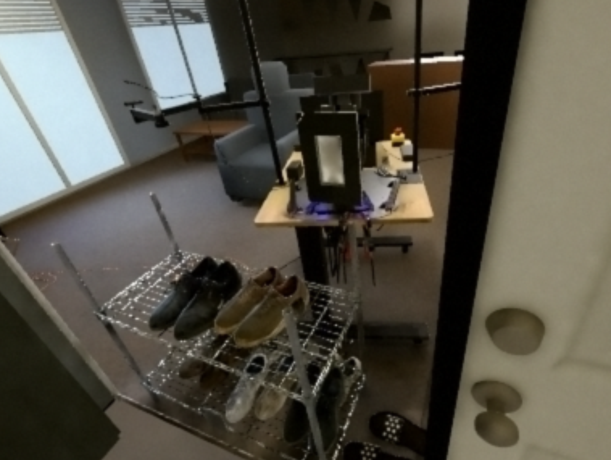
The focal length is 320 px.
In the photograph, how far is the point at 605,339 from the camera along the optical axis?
319 millimetres

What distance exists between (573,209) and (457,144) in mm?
123

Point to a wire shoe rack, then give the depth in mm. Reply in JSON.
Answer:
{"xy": [307, 389], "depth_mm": 833}

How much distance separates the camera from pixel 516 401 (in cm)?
41.1

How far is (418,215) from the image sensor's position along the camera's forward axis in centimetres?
112.9

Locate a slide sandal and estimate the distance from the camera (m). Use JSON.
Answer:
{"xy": [411, 438], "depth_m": 1.221}

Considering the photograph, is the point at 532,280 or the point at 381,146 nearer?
the point at 532,280

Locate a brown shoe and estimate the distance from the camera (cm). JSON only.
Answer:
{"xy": [255, 323], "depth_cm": 101.6}

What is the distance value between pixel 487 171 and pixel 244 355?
1.440 m

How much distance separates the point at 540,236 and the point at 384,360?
1401 millimetres

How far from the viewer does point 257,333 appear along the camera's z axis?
100.4 cm

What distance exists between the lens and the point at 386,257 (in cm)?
218.8

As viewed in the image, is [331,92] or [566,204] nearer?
[566,204]

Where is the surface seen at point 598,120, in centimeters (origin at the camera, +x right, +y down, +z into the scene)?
(23.1, -8.6, 22.5)

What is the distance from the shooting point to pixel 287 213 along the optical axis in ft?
4.195

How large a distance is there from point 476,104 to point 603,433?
464 mm

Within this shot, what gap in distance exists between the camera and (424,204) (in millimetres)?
1188

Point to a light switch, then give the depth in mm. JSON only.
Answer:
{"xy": [342, 162], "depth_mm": 416}

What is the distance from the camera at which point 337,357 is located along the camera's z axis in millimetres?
1497

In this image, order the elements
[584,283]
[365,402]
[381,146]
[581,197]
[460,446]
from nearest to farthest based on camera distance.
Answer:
[581,197] < [584,283] < [460,446] < [365,402] < [381,146]

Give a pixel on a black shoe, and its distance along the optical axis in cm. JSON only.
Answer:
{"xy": [205, 302], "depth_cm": 111.8}

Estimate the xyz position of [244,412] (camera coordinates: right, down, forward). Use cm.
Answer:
(-21.1, 69.3, 128.0)
